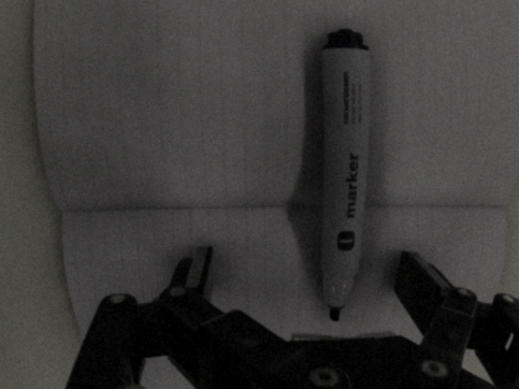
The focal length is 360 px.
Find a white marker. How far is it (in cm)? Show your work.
Pixel: (349, 184)
Edge pixels: (323, 174), (366, 175)
Size in the image = √((366 − 323)² + (175 − 174)²) = 43 px
True size ≈ 1.6 cm
Distance = focal length × true size / size in the image = 360 × 1.6 / 43 = 13.4 cm
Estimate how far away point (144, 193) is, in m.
0.148
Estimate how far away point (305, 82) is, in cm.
12.7
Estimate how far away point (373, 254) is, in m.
0.154
